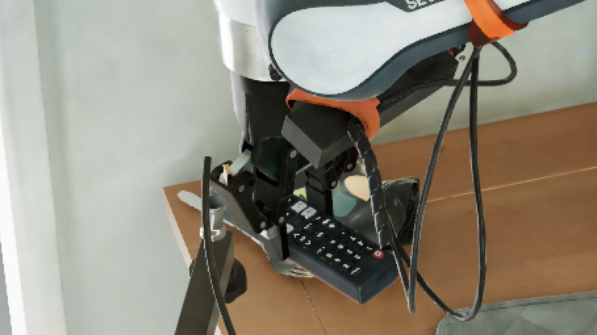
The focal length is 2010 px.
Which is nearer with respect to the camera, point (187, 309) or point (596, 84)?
point (187, 309)

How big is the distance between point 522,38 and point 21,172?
1.523 ft

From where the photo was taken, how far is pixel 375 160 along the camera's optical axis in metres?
1.328

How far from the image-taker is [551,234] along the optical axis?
172.6 cm

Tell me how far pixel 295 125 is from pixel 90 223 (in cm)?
51.1

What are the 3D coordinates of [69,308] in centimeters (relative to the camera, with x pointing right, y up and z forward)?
(-21.3, -13.1, 186.2)

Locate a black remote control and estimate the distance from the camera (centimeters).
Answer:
[363,272], 146.5 centimeters

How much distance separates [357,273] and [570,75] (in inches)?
18.66

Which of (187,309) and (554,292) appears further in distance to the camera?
(554,292)

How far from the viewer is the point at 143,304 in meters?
1.886

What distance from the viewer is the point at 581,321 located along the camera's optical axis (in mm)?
1626

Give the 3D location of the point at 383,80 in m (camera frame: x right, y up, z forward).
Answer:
(0.052, 0.053, 1.234)

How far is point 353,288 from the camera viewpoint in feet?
4.791

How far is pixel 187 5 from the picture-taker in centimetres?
168.4

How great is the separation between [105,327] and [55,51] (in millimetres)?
330

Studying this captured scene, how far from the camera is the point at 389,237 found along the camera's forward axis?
131.3cm

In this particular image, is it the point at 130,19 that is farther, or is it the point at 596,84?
the point at 596,84

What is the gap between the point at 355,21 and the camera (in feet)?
3.958
